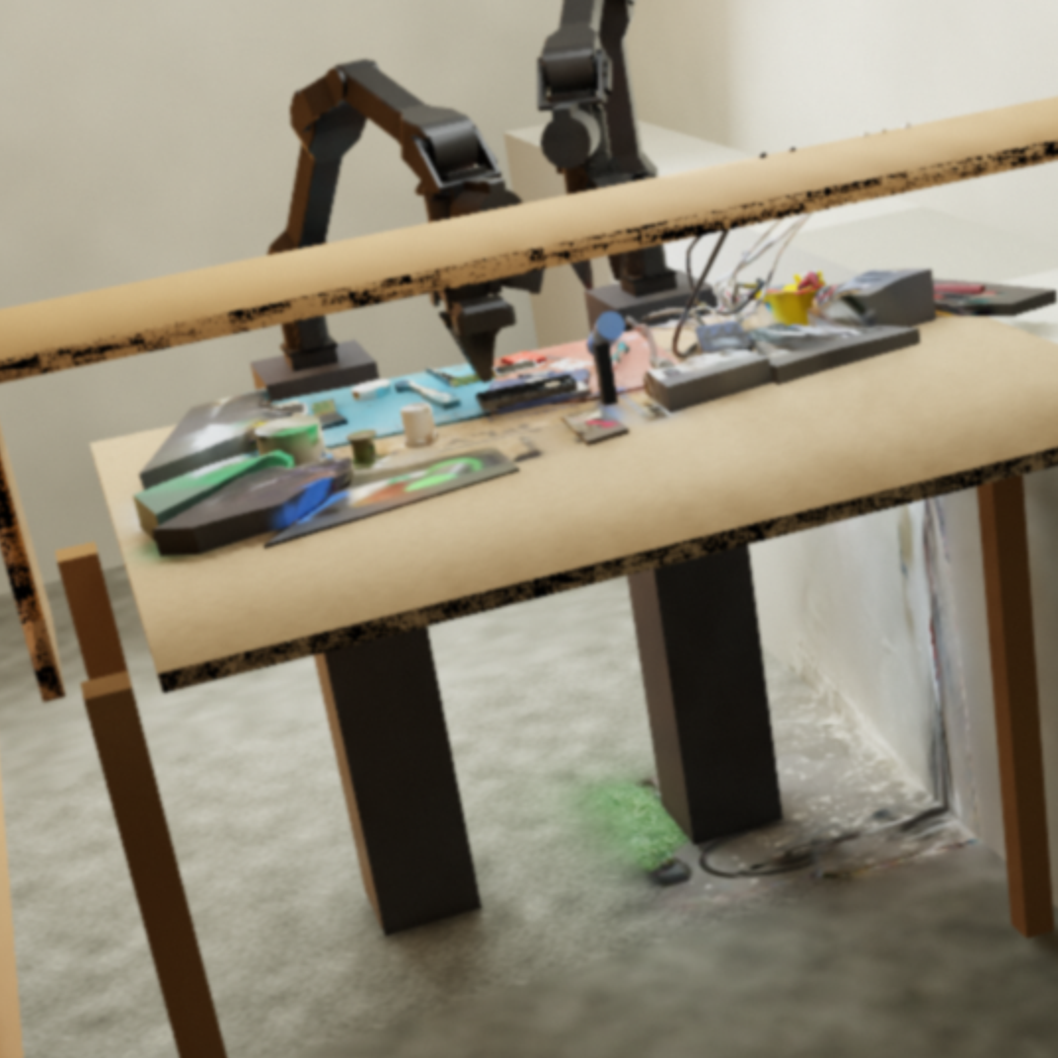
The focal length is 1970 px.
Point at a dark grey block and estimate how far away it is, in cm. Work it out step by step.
Location: (903, 287)
Opposite edges: (813, 298), (933, 298)
Size in pixels = 933 - 813 = 120 px
True size ≈ 13.8 cm
Distance from the camera = focal length * true size / size in pixels = 1970 * 13.8 / 120 = 226.6 cm
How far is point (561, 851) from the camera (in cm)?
288.7
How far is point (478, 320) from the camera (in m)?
2.038
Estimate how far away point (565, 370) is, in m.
2.278
